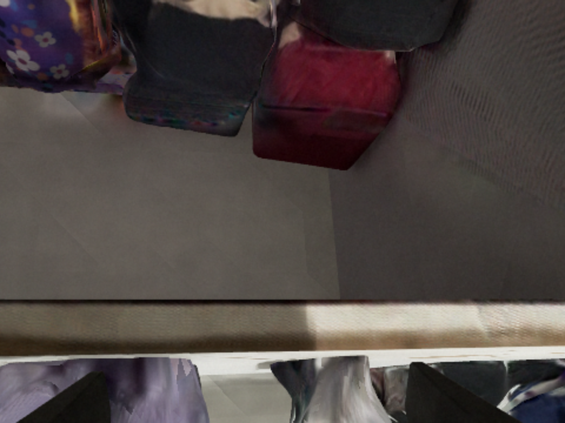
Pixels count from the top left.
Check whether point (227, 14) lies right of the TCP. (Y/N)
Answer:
N
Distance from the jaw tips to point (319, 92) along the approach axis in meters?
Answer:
around 0.396 m
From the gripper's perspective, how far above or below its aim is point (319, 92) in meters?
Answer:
up 0.018 m
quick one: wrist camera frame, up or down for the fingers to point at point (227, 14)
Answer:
up
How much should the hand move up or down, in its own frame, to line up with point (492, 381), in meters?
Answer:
down 0.168 m
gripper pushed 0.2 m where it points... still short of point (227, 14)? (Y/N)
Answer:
Y
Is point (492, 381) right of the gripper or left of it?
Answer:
right
